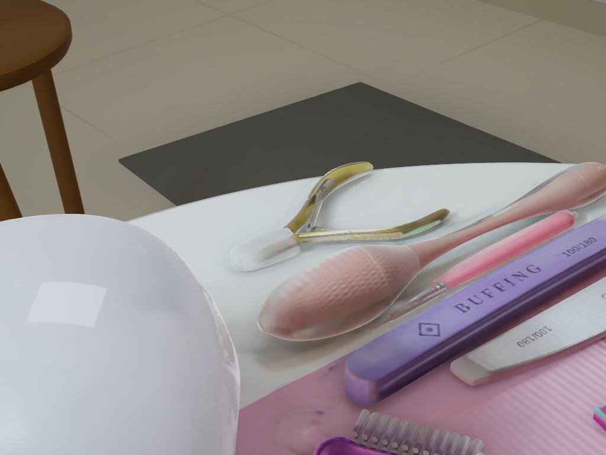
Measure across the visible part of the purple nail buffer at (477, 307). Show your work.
Actual span ≈ 2.2 cm
Endpoints: (466, 287), (492, 332)
Span in the image = sqrt((492 - 466)^2 + (332 - 287)^2) = 52 px
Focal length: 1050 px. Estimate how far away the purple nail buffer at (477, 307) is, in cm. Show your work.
Depth = focal length * actual span / span in the image = 1050 * 2.2 / 52 = 44.4 cm
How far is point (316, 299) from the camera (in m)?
0.427
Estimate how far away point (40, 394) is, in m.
0.275
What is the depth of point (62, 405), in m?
0.274
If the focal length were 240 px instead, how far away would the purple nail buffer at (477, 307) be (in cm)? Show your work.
Depth = focal length * actual span / span in the image = 240 * 2.2 / 52 = 10.2 cm
